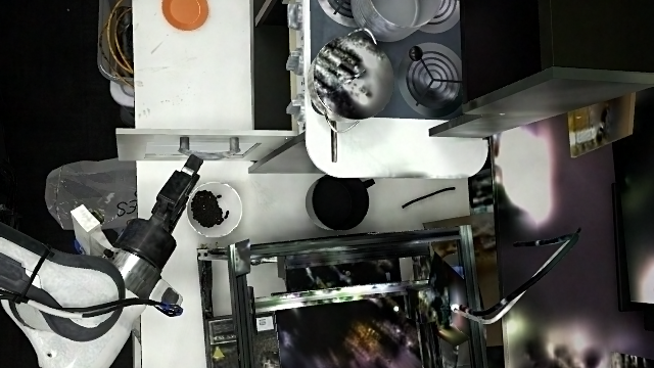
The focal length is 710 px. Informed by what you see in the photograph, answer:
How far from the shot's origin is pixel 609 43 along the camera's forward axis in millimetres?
726

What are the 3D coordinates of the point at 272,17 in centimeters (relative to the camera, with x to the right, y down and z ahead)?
(-11.1, -33.8, 143.4)

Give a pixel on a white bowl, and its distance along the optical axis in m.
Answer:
(229, 200), 1.493 m

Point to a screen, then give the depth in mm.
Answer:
(648, 314), 1183 mm

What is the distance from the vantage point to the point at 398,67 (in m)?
1.073

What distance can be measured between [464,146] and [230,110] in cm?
61.1

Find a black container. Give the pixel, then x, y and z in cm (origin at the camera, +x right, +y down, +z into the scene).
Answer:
(352, 207), at (5.6, 5.1, 157.5)

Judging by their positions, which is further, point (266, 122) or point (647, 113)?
point (266, 122)

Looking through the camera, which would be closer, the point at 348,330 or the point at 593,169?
the point at 348,330

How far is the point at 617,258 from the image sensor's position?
3.931ft

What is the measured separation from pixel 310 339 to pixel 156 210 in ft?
1.033

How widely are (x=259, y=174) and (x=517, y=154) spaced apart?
58.6 cm

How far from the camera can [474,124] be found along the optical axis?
0.975 metres

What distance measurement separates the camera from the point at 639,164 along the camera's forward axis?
3.816 feet

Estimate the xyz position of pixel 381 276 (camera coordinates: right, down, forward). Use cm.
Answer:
(9.1, 15.4, 117.3)

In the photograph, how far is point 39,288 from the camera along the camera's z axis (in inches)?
30.61

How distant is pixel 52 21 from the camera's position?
2276mm

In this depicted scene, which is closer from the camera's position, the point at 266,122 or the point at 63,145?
the point at 266,122

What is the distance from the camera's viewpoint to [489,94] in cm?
82.5
